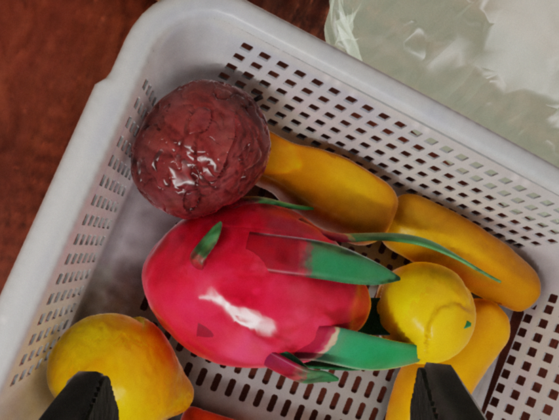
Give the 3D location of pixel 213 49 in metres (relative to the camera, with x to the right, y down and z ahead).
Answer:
(-0.035, -0.084, 0.386)

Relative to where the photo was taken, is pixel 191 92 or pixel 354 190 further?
pixel 354 190

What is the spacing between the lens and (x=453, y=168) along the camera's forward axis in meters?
0.427

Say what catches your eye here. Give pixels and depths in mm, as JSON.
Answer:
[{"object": "white plastic basket", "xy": [215, 36], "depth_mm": 373}, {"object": "dark red round fruit", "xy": [191, 136], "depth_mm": 365}, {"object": "pink red fruit", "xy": [299, 319], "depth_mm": 378}]

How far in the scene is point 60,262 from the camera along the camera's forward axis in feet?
1.124

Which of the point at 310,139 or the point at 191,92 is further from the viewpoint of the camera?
the point at 310,139

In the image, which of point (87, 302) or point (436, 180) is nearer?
point (87, 302)

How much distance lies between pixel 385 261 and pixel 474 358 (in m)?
0.085

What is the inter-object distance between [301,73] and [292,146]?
6.4 cm

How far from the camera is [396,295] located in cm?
42.9

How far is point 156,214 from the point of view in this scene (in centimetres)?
45.0

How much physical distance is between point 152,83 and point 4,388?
0.164m

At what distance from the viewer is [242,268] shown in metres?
0.372

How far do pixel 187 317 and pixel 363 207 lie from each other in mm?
126

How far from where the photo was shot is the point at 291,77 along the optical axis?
1.276 ft

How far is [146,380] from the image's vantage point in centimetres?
38.8

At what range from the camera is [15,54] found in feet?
1.404

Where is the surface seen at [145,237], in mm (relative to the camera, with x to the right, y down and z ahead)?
(-82, 17, 448)
